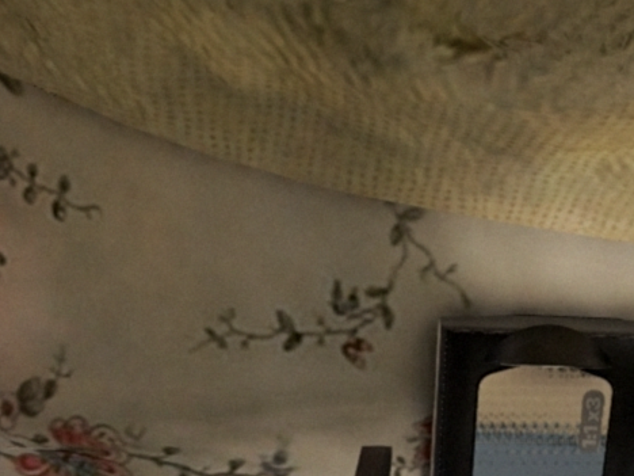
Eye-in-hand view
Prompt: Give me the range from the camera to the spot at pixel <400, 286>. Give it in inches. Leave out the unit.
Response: 7.2

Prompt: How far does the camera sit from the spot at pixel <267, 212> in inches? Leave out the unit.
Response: 7.2

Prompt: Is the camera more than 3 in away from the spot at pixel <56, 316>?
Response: yes

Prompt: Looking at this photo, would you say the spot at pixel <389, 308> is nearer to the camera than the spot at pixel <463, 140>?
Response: no

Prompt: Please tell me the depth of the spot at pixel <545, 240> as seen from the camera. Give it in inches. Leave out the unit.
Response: 6.8

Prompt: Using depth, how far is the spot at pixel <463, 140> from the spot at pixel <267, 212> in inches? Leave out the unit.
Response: 2.2

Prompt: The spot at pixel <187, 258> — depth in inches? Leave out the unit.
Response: 7.4

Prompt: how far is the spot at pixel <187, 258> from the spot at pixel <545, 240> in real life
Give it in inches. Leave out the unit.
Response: 3.9

